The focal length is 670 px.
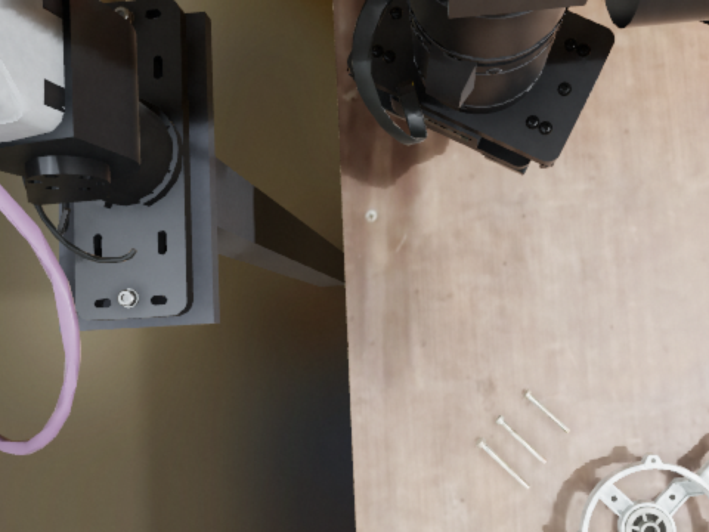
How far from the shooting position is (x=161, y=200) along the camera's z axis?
16.55 inches

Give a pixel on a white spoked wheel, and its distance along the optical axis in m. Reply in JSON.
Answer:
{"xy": [644, 510], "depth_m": 0.399}

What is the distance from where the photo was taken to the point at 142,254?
0.42 metres

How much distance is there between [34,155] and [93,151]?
26mm

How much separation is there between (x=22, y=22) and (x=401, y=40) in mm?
148

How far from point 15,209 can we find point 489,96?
20.5 cm

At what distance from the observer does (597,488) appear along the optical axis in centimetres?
38.9

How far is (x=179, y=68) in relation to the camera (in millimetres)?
427

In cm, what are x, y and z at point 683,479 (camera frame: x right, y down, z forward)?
(20.0, 13.0, 39.6)

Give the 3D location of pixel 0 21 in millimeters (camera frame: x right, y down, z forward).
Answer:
(-126, -87, 249)

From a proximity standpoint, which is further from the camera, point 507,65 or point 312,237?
point 312,237

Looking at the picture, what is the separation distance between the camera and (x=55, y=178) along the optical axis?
307 millimetres

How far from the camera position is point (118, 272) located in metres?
0.42

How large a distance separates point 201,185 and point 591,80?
265 millimetres

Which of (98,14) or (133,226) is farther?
(133,226)

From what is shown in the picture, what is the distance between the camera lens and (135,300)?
0.41m

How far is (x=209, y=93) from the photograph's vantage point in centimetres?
46.0
